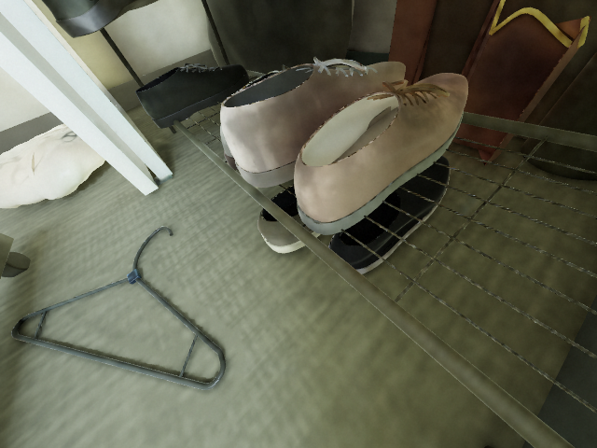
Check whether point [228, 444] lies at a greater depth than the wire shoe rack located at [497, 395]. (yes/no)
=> yes
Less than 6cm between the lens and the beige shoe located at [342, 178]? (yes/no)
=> no
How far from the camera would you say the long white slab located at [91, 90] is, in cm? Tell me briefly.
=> Maybe 36.2cm.
